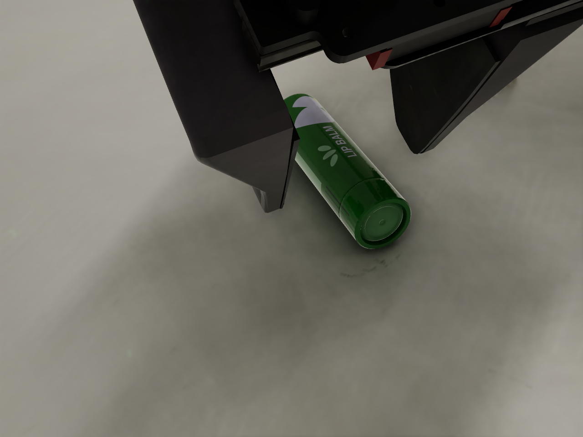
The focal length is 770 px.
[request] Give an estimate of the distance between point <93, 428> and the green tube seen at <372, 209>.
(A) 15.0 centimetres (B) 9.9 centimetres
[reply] B
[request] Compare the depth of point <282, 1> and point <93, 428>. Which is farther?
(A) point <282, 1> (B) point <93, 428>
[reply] B
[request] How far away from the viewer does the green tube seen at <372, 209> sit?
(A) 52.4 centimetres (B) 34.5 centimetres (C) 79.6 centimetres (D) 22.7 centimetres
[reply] D
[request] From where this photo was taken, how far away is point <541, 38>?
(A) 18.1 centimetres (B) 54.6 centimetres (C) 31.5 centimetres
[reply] A
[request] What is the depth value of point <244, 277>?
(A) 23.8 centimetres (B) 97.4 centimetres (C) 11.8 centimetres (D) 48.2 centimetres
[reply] A
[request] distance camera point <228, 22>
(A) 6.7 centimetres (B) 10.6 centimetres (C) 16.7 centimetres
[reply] C
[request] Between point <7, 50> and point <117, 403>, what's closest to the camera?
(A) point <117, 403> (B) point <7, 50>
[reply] A
